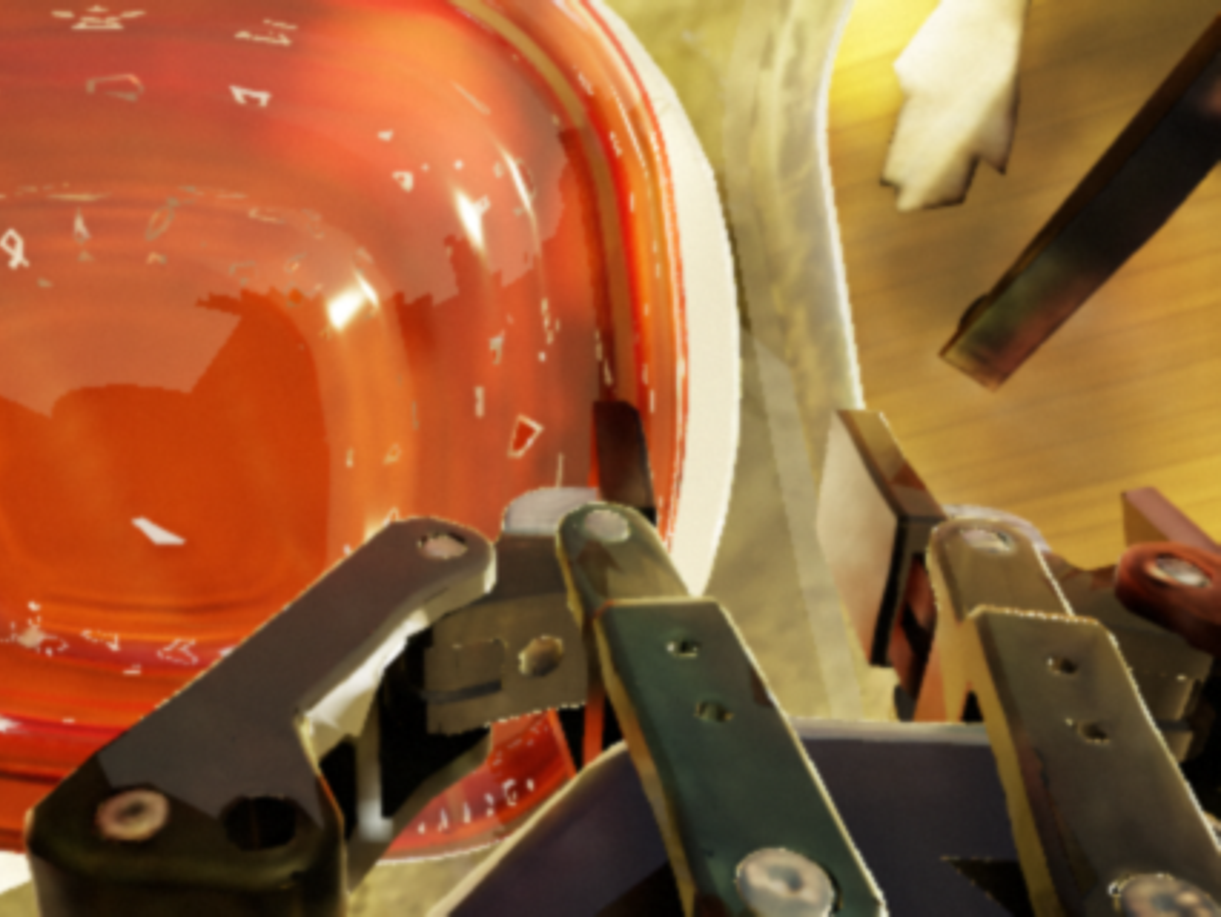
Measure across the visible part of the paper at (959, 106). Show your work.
Real size ≈ 11.1 cm
Edges: (903, 99), (1017, 114)
Apparent size = sqrt((1017 - 903)^2 + (114 - 99)^2) = 115 px
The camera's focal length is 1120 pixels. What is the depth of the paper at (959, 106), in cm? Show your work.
Depth = focal length * real size / apparent size = 1120 * 11.1 / 115 = 108.1 cm
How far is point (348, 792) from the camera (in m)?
0.107
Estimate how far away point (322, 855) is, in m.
0.079
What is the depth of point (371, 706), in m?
0.105
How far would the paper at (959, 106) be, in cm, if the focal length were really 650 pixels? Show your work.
Depth = focal length * real size / apparent size = 650 * 11.1 / 115 = 62.7 cm
